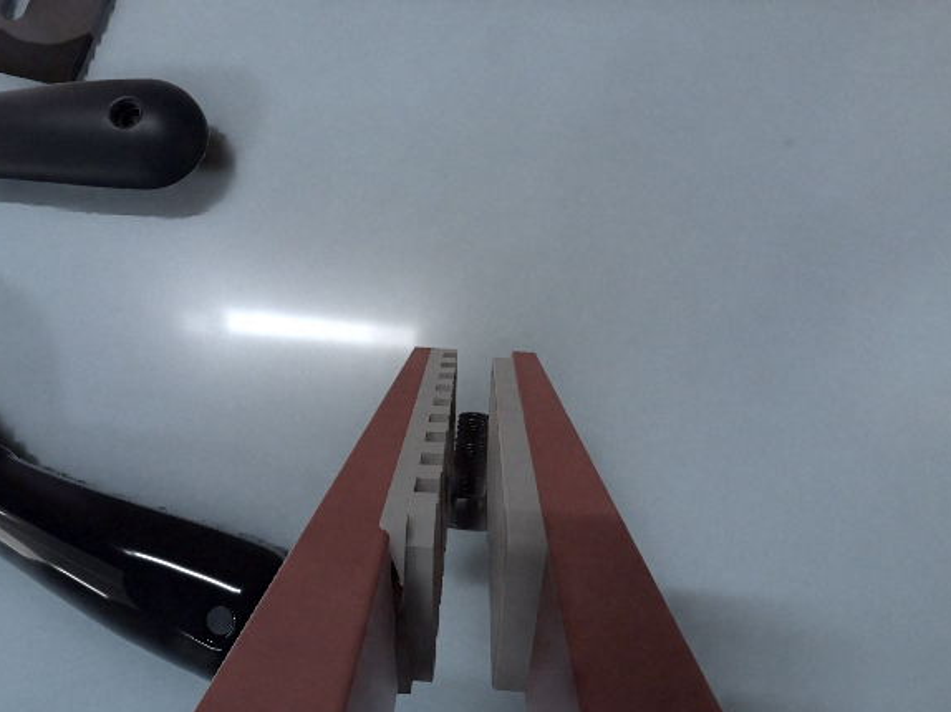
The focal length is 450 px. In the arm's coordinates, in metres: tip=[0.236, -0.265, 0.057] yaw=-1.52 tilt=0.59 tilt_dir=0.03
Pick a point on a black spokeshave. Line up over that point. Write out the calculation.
Black spokeshave: at (52, 139)
Spot straight below the gripper: (469, 421)
Gap right in the picture ≈ -0.093 m
Gap up in the picture ≈ 0.056 m
Picture right, in the arm's axes = (cos(yaw), sin(yaw)) = (cos(-1.52), sin(-1.52)) = (0.051, -0.999)
Picture up, in the arm's axes = (-sin(yaw), cos(yaw)) = (0.999, 0.051)
Move = gap right * picture right + gap up * picture up = -0.093 * (0.051, -0.999) + 0.056 * (0.999, 0.051) = (0.051, 0.096) m
Target = tip + move = (0.236, -0.265) + (0.051, 0.096) = (0.287, -0.169) m
Distance to move = sqrt(0.051^2 + 0.096^2) = 0.109 m
Lined up before moving (within 0.02 m)? 0.109 >= 0.02, so no
